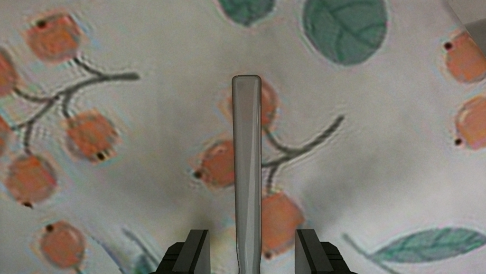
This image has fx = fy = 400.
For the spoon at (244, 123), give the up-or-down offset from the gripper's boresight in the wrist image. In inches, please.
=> 1.9 inches up
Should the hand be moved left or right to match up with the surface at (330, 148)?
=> right
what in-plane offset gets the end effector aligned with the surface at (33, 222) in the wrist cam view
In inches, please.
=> 3.7 inches to the left; 0.2 inches up
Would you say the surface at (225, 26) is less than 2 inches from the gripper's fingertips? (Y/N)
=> N
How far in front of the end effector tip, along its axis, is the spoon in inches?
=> 0.8 inches
